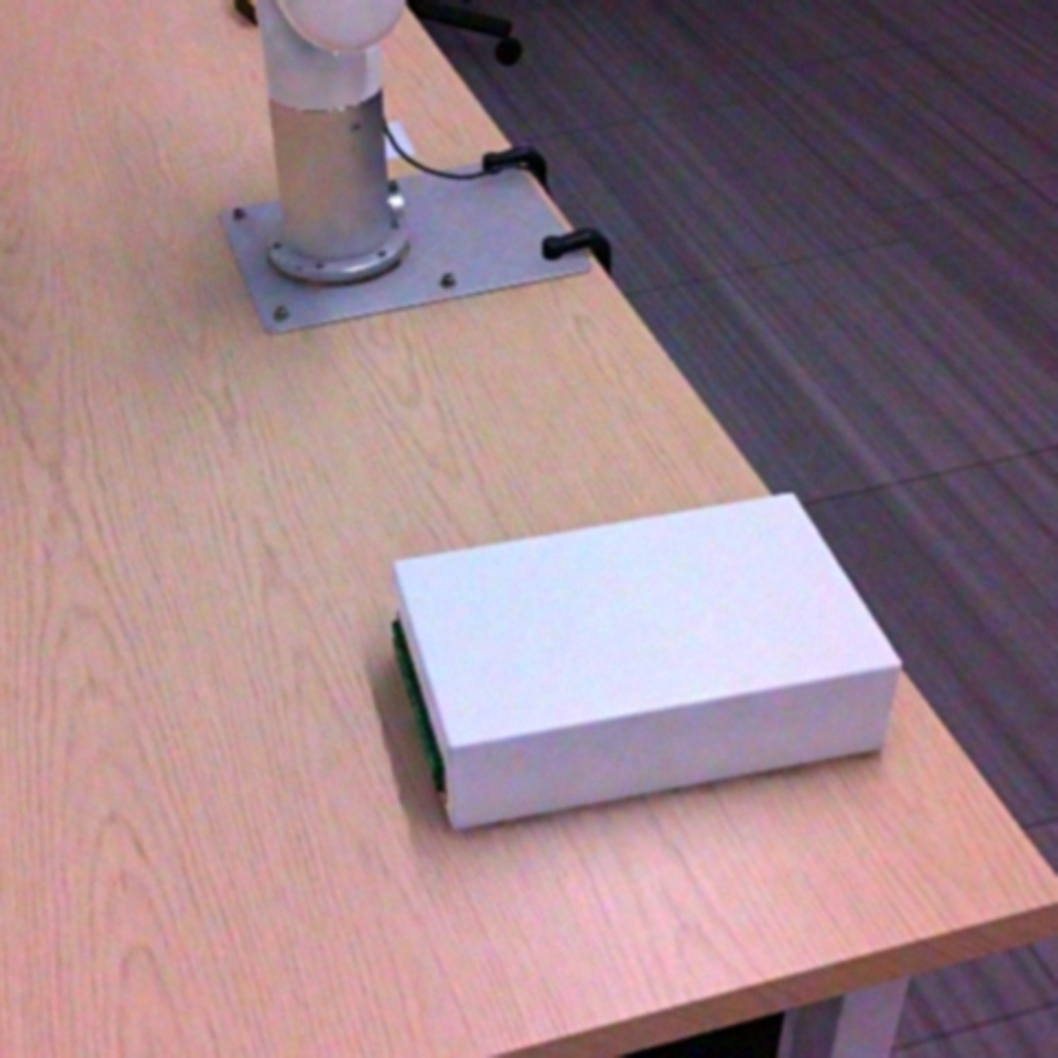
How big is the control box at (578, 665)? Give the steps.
Real span ≈ 27.3 cm
Endpoints: (408, 698), (868, 611)
Span in the image = √((868 − 408)² + (698 − 611)²) = 468 px
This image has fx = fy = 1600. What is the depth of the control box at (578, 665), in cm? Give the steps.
Depth = focal length × real span ÷ span in the image = 1600 × 27.3 ÷ 468 = 93.3 cm
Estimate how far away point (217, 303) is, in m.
1.382
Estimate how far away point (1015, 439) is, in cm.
234.0
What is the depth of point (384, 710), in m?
1.001
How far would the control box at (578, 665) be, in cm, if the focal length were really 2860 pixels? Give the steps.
Depth = focal length × real span ÷ span in the image = 2860 × 27.3 ÷ 468 = 166.8 cm
